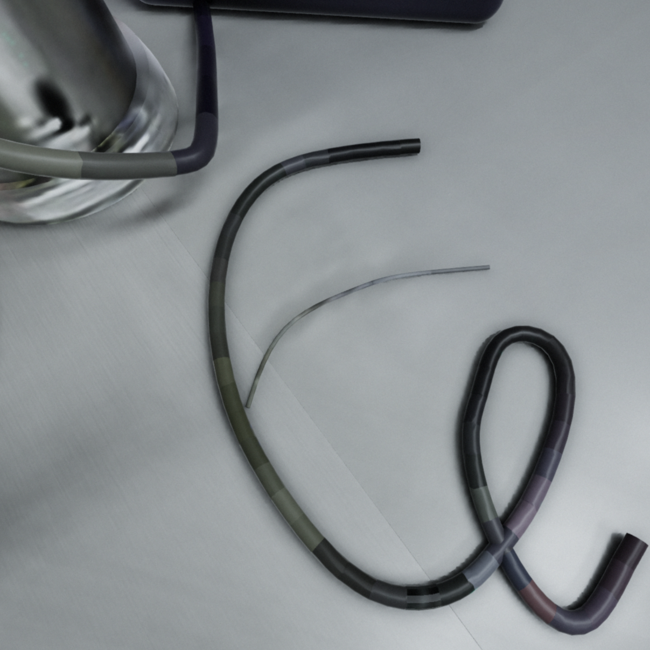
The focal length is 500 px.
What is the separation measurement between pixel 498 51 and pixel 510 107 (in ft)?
0.170

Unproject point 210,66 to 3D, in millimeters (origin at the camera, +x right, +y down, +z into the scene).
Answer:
(-68, -153, 298)

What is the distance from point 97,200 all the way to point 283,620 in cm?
24.9

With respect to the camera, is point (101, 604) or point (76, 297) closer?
point (101, 604)

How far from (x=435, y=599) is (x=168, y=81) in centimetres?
34.3

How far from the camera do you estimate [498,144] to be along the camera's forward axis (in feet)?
1.070

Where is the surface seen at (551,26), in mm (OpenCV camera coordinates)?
(165, -218, 367)

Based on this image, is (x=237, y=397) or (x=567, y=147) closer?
(x=237, y=397)

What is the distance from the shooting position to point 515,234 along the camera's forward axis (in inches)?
11.84

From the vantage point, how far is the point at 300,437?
10.09 inches

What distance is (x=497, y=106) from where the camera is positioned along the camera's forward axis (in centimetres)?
33.8

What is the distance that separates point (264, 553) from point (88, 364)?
137 millimetres

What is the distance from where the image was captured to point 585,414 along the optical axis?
0.260 meters

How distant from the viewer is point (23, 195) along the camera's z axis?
10.97 inches

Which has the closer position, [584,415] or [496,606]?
[496,606]

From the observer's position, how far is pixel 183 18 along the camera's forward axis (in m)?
0.372

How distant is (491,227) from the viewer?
0.993 feet
